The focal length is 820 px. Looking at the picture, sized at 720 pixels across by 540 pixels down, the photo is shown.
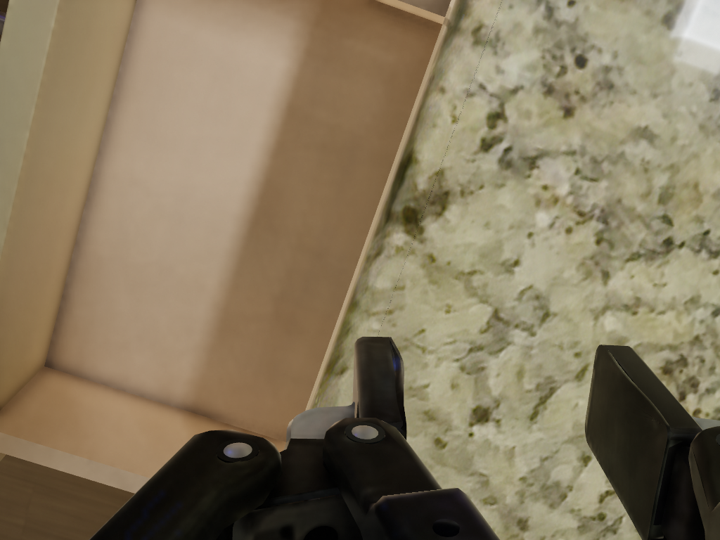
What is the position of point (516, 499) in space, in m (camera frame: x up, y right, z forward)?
(-0.084, 0.057, 0.300)

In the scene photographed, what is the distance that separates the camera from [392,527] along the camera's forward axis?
0.09 metres

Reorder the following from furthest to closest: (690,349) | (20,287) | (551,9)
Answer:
(20,287), (690,349), (551,9)

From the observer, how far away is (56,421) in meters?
0.39

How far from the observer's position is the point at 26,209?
1.091ft

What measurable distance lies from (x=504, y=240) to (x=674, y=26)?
8.4 centimetres

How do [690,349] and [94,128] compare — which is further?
[94,128]

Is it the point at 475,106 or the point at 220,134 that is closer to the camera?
the point at 475,106

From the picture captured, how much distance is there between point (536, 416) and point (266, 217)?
0.18m

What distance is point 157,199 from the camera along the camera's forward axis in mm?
413

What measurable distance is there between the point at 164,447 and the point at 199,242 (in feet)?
0.34

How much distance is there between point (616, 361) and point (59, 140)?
267 millimetres

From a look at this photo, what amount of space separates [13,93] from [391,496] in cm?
26.2

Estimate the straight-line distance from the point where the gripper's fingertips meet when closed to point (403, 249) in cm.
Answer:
11.0

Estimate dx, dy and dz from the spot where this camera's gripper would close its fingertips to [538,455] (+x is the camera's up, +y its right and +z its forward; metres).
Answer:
(-0.044, 0.038, 0.125)

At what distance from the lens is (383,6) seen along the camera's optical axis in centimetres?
38.6

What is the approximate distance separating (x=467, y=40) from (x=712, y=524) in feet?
0.61

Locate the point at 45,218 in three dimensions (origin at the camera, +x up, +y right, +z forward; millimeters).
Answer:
(23, -138, 360)

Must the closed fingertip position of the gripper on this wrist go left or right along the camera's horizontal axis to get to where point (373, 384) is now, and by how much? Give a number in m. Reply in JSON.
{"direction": "left", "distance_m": 0.024}

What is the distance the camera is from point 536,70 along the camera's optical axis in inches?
10.15

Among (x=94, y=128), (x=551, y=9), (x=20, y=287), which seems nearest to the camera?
(x=551, y=9)

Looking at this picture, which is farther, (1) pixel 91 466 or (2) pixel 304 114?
(2) pixel 304 114

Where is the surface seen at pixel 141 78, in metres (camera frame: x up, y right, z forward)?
(0.093, -0.106, 0.397)

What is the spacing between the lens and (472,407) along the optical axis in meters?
0.29

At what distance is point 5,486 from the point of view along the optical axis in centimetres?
124.0

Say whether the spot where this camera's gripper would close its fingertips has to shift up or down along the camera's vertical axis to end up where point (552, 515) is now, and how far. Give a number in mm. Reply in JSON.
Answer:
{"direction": "down", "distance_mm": 67}

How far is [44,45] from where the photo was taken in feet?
0.98
